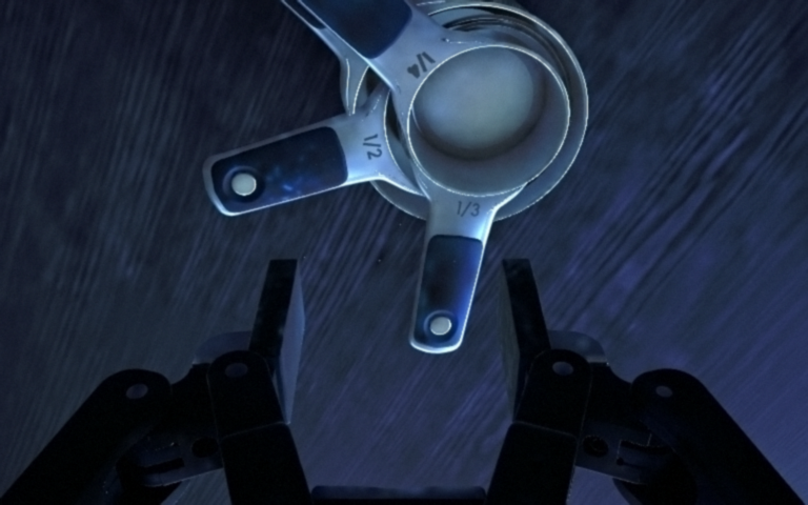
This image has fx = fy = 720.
The axial distance from the jaws to the measuring cup at pixel (466, 229) is 9.1 cm.
The left-right offset of the metal measuring cup at pixel (296, 166) with respect to the end effector is 3.8 cm left.
From the viewpoint of this photo, the metal measuring cup at pixel (296, 166) is 26.4 cm away.
Moving straight along its axis, the tool tip reaches the level of the surface at (638, 243) after 14.2 cm.
Measured at the fingertips, my distance to the surface at (18, 390) is 29.6 cm.
Only counting the approach direction, the surface at (730, 91) is forward of the fingertip plane by 14.3 cm.
